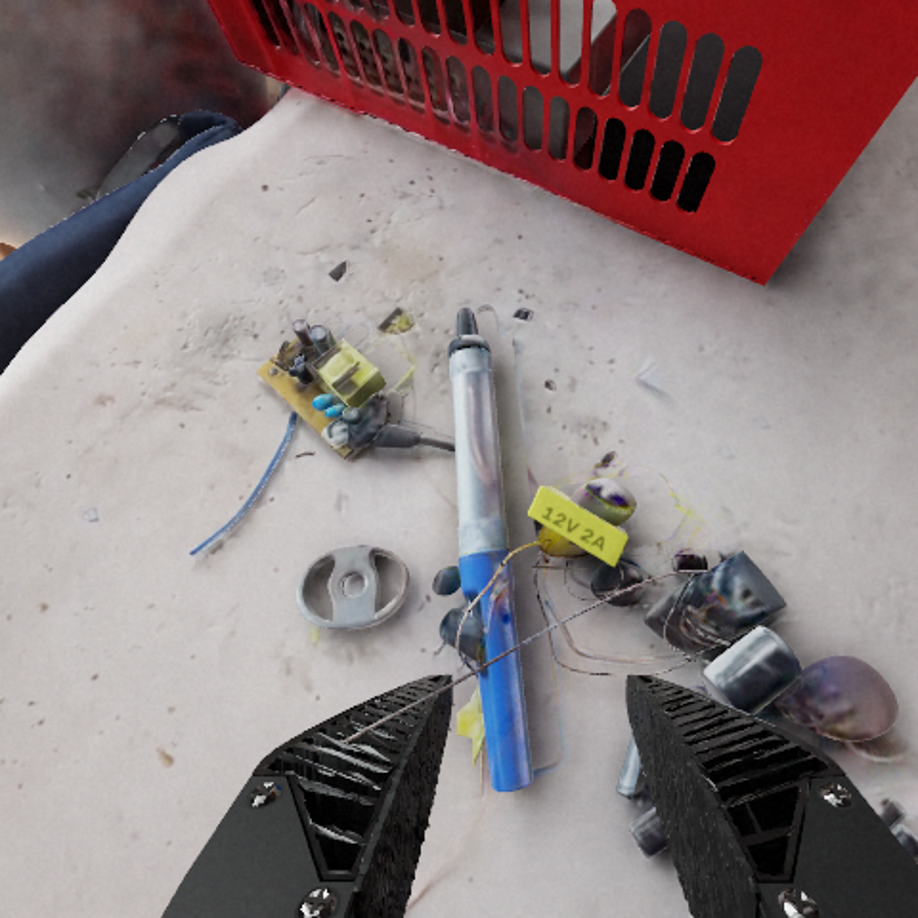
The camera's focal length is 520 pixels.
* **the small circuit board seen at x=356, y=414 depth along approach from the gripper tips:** 0.07 m
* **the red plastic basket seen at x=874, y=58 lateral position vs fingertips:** right 0.10 m
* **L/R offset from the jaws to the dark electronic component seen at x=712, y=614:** right 0.06 m
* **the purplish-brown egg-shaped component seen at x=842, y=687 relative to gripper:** right 0.10 m / down 0.02 m / forward 0.03 m
